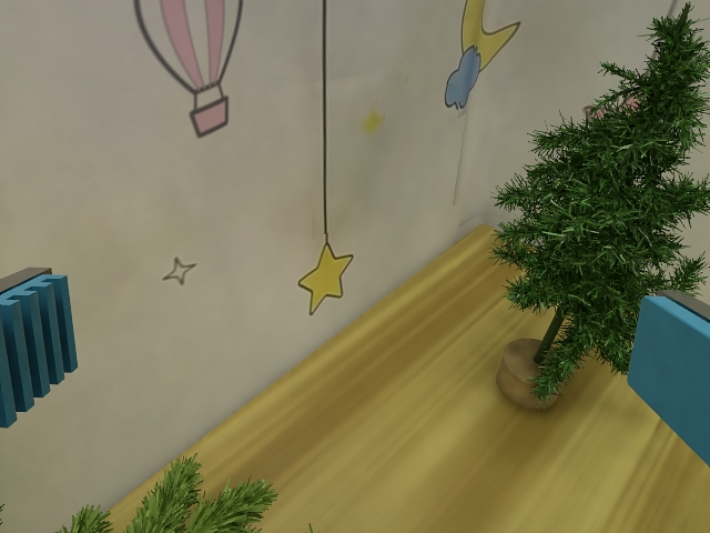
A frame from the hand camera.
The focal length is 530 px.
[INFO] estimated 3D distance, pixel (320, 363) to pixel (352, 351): 4.5cm
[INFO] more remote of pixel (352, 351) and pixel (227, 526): pixel (352, 351)
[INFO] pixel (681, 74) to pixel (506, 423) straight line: 38.4cm
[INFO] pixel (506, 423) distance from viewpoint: 59.8cm
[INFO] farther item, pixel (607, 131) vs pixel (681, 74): pixel (607, 131)
